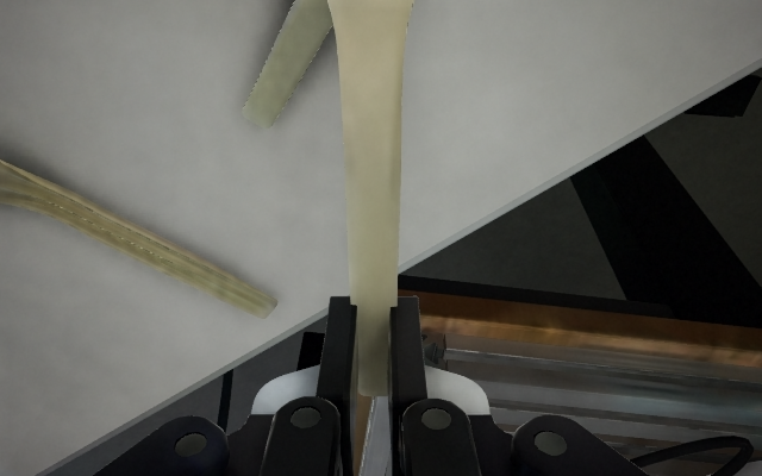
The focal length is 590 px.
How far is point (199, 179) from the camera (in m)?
0.195
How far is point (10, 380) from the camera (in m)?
0.258
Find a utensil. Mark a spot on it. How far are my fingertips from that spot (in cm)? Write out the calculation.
Where the fingertips would meet: pixel (374, 330), depth: about 14.7 cm
Utensil: pixel (262, 99), depth: about 17.5 cm
Forward = object depth - fingertip depth = 17.5 - 14.7 = 2.8 cm
Right of the fingertips: about -3.4 cm
Down from the fingertips: about -6.5 cm
Total distance = sqrt(forward^2 + right^2 + down^2) = sqrt(2.8^2 + (-3.4)^2 + (-6.5)^2) = 7.9 cm
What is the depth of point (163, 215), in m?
0.204
